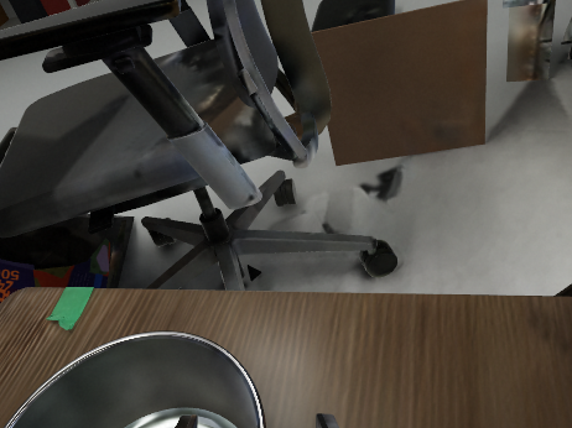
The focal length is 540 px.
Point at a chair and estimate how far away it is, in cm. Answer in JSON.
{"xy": [159, 131], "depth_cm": 91.8}
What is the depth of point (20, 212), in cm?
85.0
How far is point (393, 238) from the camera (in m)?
1.326
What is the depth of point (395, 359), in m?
0.256
